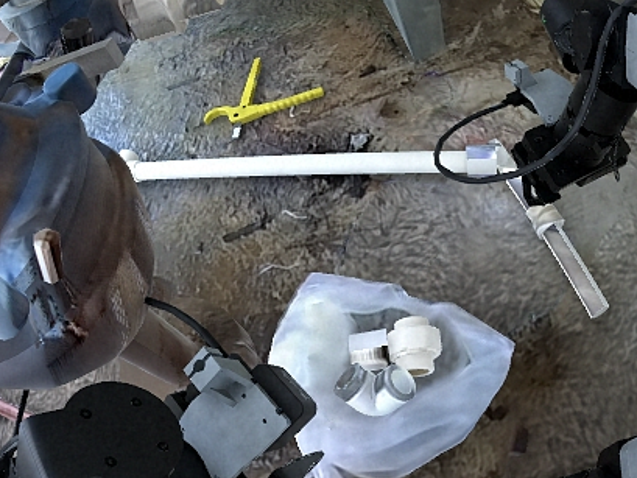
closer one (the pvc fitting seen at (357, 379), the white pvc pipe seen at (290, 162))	the pvc fitting
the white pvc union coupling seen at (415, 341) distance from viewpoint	50 cm
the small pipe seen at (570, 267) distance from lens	53 cm
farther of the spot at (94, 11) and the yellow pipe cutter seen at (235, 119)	the yellow pipe cutter seen at (235, 119)
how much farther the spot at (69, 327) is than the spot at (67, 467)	9 cm
